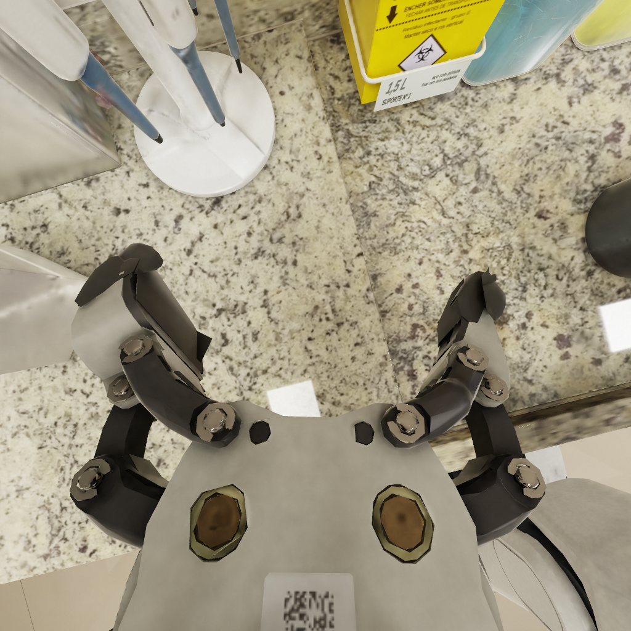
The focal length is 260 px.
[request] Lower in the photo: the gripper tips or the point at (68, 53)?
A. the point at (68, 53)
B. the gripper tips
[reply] B
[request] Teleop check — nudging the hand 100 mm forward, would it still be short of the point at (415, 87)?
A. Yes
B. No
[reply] A
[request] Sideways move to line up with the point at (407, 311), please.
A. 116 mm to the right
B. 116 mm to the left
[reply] A
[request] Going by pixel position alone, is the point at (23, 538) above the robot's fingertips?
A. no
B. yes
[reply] A
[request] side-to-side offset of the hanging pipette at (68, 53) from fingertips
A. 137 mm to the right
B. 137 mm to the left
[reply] B
